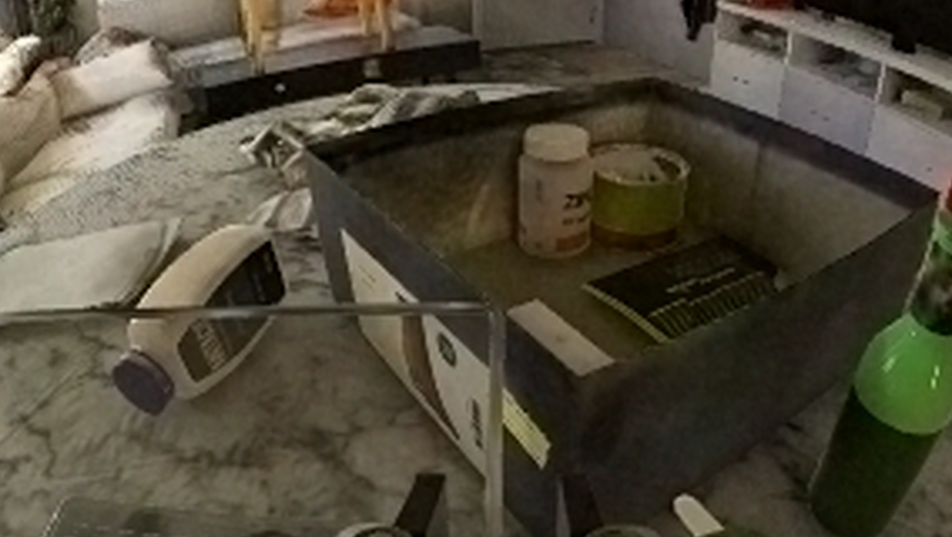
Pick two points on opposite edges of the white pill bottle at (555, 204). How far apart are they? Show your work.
True size ≈ 5.2 cm
Edge pixels: (519, 204), (589, 204)
Size in the image = 589 - 519 = 70 px
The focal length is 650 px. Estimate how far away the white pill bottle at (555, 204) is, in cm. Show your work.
Distance = focal length * true size / size in the image = 650 * 5.2 / 70 = 48.3 cm
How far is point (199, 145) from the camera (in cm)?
74.1
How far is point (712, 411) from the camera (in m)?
0.273
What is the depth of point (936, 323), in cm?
21.7
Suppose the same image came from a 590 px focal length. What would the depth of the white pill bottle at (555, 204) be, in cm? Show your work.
Distance = focal length * true size / size in the image = 590 * 5.2 / 70 = 43.8 cm
